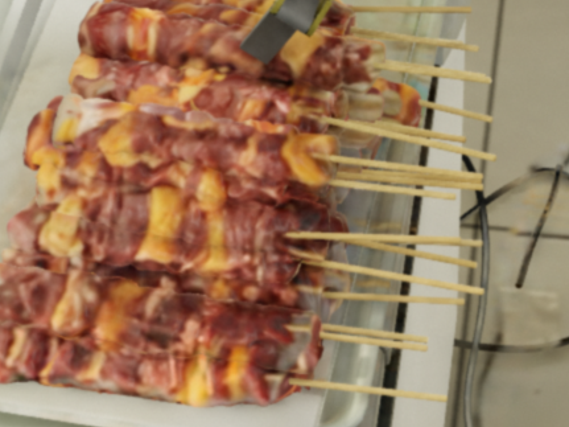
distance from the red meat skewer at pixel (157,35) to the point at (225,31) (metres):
0.05
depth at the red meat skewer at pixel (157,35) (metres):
1.53
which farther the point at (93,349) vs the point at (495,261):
point at (495,261)
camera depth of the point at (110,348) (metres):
1.46
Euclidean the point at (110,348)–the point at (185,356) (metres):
0.05
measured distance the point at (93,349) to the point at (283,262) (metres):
0.14
